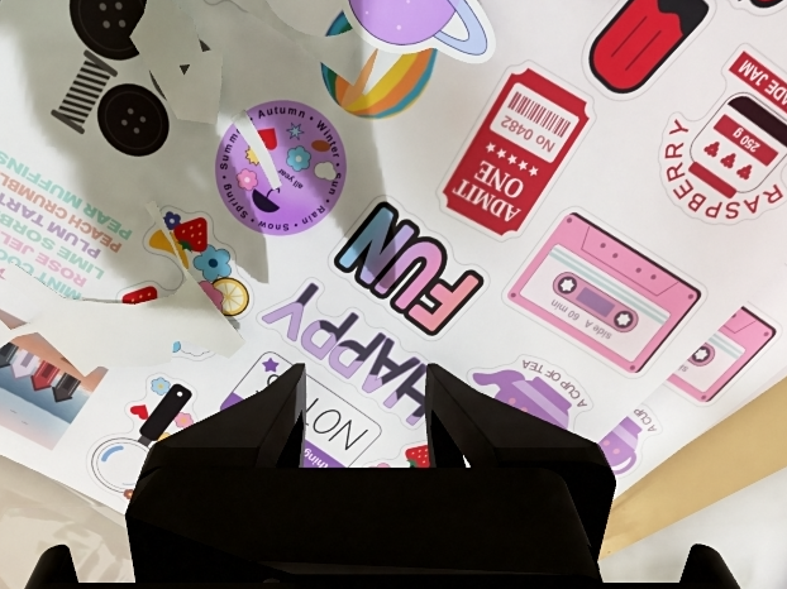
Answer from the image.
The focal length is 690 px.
Query: how much the gripper must go left-right, up-down and front-back for touching the notched white scrap seen at x=167, y=24 in millimeters? Digits only. Count left and down and forward as positive.
Result: (50, -91, 25)
Query: What distance lies between the large white scrap seen at x=84, y=348 and the tips of the gripper in millimeters? Digits only.
Result: 91
Query: how far forward along the gripper's axis is the surface at x=785, y=111 relative to the finger tips
I need it in millimeters. Digits only.
Result: 27
